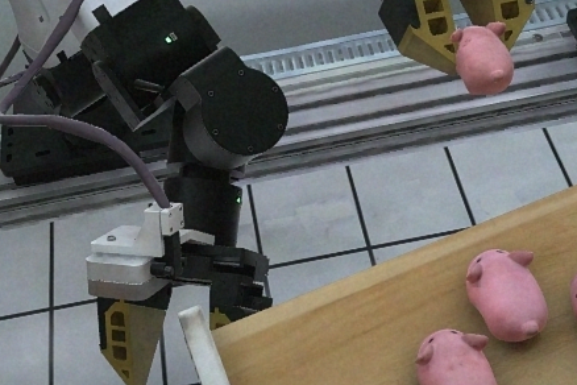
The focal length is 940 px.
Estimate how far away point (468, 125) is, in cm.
97.2
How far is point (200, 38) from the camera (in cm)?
66.8
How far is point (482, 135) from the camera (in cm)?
96.1
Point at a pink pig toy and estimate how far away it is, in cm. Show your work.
Pixel: (482, 48)
Endpoints: (476, 26), (490, 94)
Size in the image = √((490 - 476)² + (94 - 26)²) = 69 px
Physical size ≈ 4.0 cm
Depth = focal length · physical size / size in the image = 940 · 4.0 / 69 = 54.5 cm
